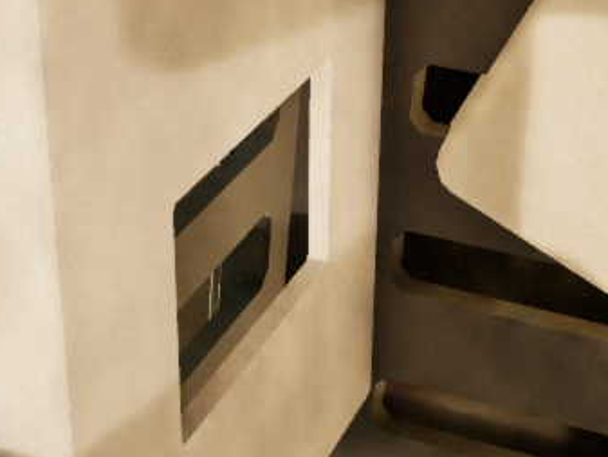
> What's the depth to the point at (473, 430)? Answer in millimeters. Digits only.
213
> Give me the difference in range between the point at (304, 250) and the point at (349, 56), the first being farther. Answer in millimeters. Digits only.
25
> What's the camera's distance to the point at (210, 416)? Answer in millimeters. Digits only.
124
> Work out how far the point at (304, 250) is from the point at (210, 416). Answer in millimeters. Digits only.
46
